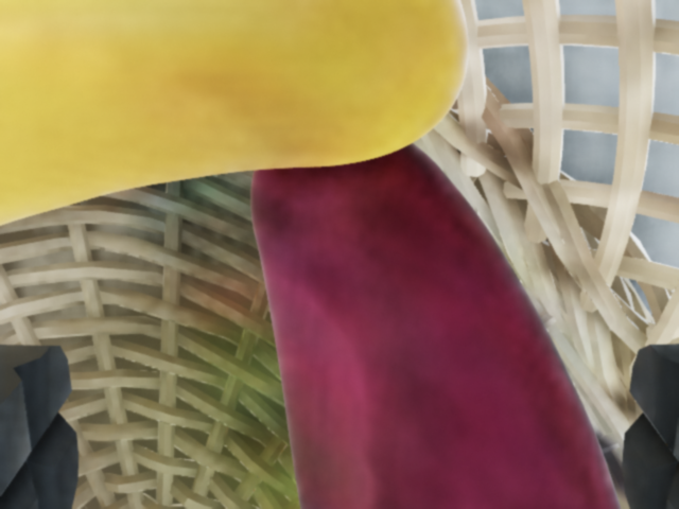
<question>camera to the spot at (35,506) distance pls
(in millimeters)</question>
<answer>Roughly 69 mm from the viewpoint.</answer>
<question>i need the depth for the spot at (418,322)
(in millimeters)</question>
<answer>100 mm, roughly.</answer>
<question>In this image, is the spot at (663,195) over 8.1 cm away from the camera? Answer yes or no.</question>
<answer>yes</answer>
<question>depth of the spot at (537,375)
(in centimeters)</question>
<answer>It's roughly 10.6 cm from the lens.</answer>
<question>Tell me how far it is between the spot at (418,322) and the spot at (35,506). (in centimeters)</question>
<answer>They're about 4.9 cm apart.</answer>
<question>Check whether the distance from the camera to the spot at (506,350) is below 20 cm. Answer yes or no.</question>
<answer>yes</answer>
